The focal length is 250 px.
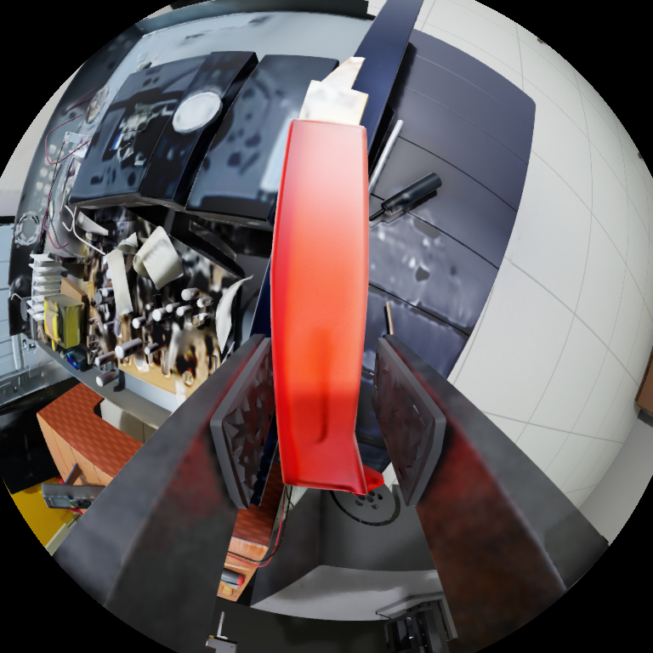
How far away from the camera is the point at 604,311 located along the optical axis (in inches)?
20.42

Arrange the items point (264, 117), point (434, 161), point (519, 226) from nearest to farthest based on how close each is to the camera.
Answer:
1. point (264, 117)
2. point (434, 161)
3. point (519, 226)

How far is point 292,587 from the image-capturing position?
0.310 metres

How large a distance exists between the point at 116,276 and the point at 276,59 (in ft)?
0.566

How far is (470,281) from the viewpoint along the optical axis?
6.37 inches

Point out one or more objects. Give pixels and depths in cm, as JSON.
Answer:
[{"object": "black cylindrical handle", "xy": [432, 183], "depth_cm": 13.7}, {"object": "metal rod", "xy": [376, 171], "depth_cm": 14.2}]

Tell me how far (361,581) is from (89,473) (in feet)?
1.760

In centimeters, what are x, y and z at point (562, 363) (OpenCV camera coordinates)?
(79.8, 12.5, 55.8)

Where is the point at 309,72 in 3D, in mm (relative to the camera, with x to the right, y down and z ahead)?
(-10, -148, 89)

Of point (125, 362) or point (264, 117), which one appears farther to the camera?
point (125, 362)

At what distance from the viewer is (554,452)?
64.5cm

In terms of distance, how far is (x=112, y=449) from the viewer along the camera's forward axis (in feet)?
0.836

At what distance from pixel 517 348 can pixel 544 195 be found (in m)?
0.472

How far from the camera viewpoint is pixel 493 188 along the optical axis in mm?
146

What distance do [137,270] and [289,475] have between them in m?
0.131

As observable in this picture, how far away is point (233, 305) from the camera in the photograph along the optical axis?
14.0 cm

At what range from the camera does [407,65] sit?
12.2 centimetres

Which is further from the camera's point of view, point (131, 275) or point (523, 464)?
point (131, 275)
